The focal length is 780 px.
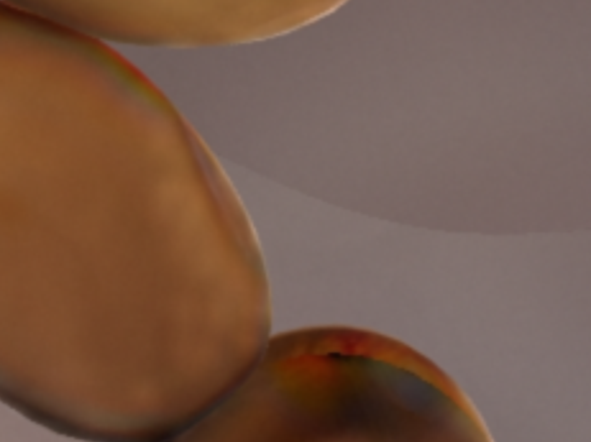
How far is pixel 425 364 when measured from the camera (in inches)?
5.44

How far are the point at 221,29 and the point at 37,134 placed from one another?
0.031 metres

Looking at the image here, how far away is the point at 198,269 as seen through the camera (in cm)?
11.7

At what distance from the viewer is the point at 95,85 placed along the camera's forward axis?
0.370ft

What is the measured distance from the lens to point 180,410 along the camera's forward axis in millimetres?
124

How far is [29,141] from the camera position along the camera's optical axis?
0.106 m

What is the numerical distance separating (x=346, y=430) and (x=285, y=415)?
10 mm

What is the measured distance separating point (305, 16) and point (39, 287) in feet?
0.181

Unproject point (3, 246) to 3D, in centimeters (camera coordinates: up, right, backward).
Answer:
(-0.4, -4.1, -10.7)

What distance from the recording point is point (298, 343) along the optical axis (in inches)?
5.32

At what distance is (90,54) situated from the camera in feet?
0.380

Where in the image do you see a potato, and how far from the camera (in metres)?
(165, 274), 0.114 metres

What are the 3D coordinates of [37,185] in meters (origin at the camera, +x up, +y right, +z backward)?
(0.005, -0.036, -0.106)

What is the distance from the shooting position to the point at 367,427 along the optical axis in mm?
123

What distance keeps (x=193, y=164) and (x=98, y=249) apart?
0.067ft
